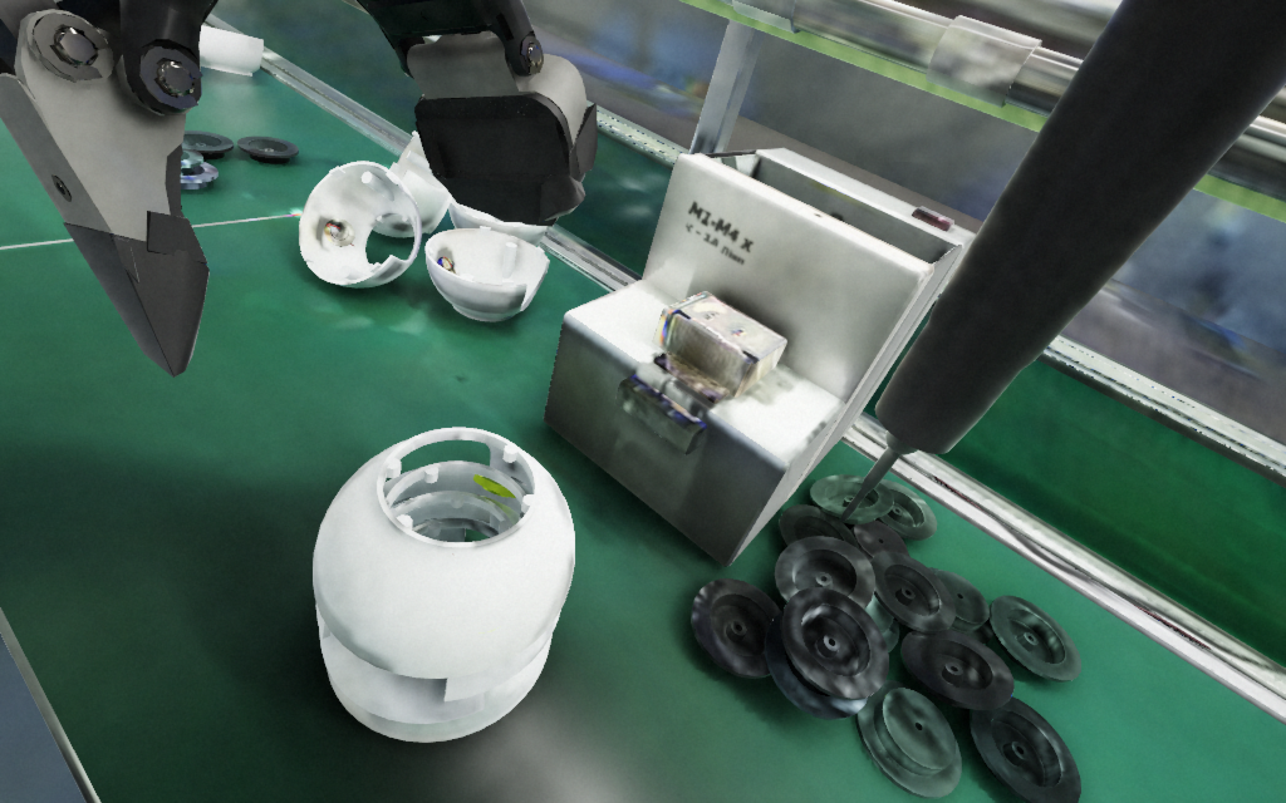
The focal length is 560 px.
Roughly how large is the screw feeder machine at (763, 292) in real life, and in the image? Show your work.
Physical size ≈ 20.2 cm
Opposite edges: (625, 486), (847, 175)
Size in the image = √((847 - 625)² + (486 - 175)²) = 382 px
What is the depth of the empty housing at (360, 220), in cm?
34.9
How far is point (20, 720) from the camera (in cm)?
81.0
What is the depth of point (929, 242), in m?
0.28
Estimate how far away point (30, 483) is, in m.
0.20
